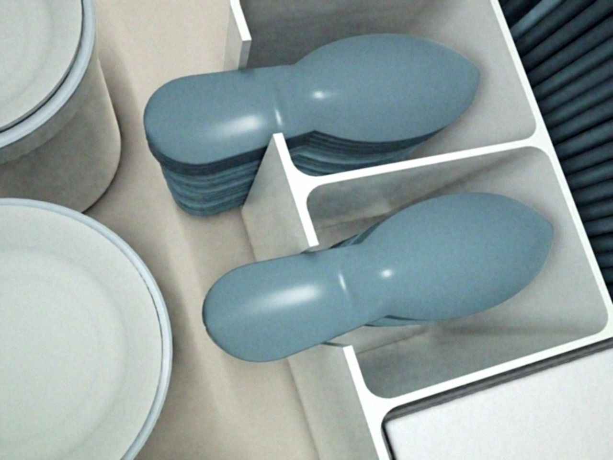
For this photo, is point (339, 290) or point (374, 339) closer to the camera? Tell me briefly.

point (339, 290)

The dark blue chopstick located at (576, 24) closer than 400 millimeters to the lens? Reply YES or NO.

YES

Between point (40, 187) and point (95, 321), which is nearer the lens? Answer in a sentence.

Point (95, 321) is closer to the camera.

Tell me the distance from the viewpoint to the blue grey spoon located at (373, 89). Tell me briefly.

Depth: 216 millimeters.

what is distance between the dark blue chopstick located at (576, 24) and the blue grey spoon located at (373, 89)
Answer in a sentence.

My estimate is 82 millimeters.

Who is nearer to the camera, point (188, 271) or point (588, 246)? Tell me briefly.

Should be point (588, 246).

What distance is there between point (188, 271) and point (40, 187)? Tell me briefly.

104 millimeters

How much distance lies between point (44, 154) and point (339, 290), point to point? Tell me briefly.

Best guess: 132 millimeters.

